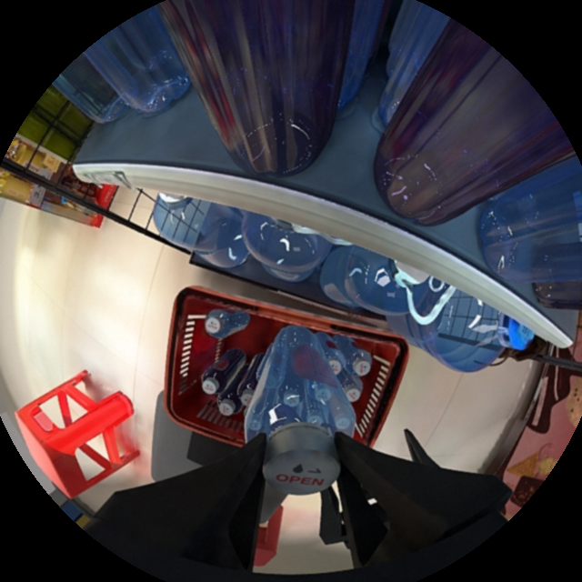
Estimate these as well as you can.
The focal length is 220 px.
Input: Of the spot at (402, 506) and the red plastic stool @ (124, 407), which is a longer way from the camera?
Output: The red plastic stool @ (124, 407)
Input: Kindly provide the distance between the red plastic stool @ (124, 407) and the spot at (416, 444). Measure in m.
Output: 0.989 m
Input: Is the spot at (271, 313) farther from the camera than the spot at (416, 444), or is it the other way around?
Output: The spot at (271, 313)
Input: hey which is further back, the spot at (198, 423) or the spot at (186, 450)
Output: The spot at (186, 450)
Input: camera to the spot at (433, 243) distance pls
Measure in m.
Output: 0.116 m
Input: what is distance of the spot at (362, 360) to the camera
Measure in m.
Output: 0.393 m
